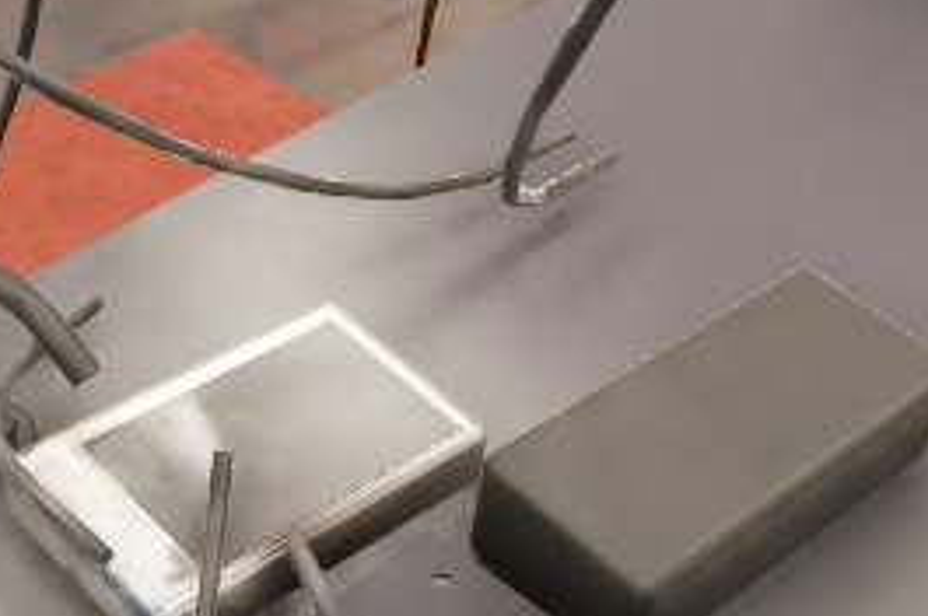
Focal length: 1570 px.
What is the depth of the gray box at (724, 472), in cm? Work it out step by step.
Real size ≈ 5.6 cm
Opposite edges: (641, 361), (787, 556)
Apparent size = sqrt((787 - 641)^2 + (556 - 361)^2) = 244 px
Depth = focal length * real size / apparent size = 1570 * 5.6 / 244 = 36.0 cm
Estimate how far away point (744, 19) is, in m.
0.539
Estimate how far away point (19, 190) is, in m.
1.626
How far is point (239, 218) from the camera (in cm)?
43.6
